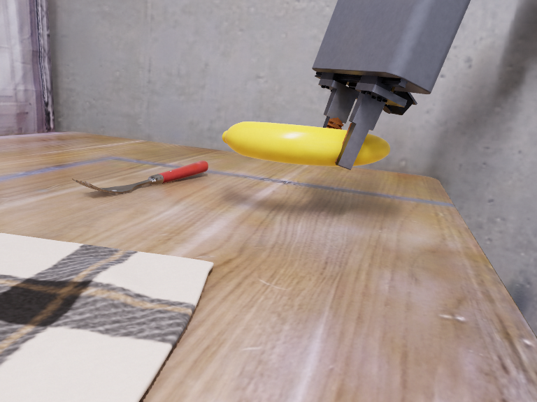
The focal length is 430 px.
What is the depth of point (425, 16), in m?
0.320
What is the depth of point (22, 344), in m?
0.175
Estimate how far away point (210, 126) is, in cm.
84.4
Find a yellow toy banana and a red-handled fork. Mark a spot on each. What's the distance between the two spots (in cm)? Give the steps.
Yellow toy banana: pixel (303, 138), depth ≈ 37.7 cm
Red-handled fork: pixel (201, 168), depth ≈ 55.8 cm
Offset in the image plane ≈ 11.8 cm
Depth offset = 55.8 - 37.7 = 18.1 cm
Distance = sqrt(offset in the image plane^2 + depth offset^2) = sqrt(11.8^2 + 18.1^2) = 21.6 cm
